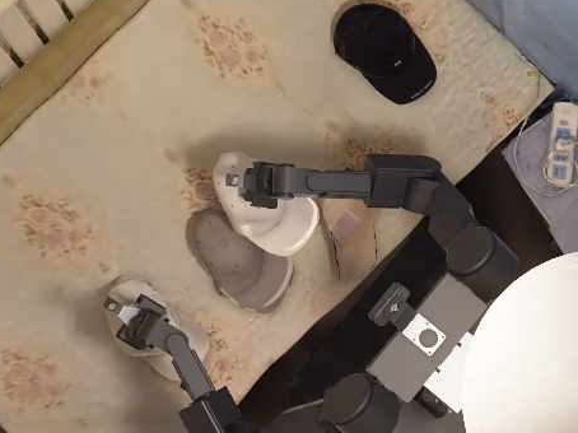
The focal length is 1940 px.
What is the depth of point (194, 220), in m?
4.694
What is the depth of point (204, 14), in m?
4.779
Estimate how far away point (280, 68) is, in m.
4.755
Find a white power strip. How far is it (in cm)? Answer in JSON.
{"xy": [563, 162], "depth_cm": 469.9}
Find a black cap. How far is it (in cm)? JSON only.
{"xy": [399, 49], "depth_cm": 466.4}
